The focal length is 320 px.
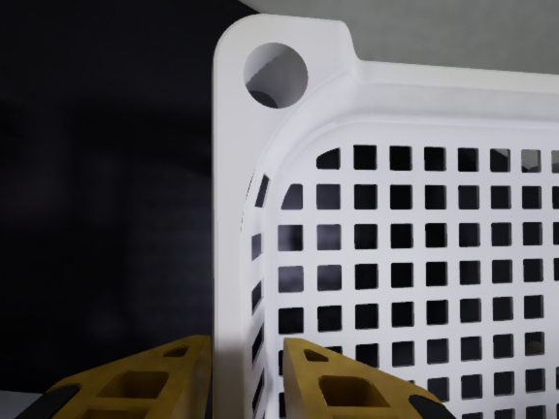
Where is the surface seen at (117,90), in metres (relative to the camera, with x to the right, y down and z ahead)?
(-0.116, -0.085, 0.220)

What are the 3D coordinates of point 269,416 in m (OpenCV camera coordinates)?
(-0.004, 0.069, 0.108)

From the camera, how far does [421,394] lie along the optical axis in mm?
64

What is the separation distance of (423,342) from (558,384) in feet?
1.09

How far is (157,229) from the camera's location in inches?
8.93

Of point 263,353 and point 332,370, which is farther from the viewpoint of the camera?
point 263,353

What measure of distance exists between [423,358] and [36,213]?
0.773 feet

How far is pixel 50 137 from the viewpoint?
0.677 feet

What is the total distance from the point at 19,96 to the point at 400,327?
26.0cm

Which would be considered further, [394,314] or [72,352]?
[394,314]

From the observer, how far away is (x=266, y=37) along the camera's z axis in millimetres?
73

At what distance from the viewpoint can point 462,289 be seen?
0.416 ft

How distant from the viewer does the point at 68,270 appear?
8.19 inches

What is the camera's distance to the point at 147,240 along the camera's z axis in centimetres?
22.4

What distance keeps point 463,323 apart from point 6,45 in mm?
301

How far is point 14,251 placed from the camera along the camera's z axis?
198 mm

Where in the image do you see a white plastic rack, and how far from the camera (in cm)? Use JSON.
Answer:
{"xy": [277, 93], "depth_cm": 9.7}

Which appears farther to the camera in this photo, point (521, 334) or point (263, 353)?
point (521, 334)
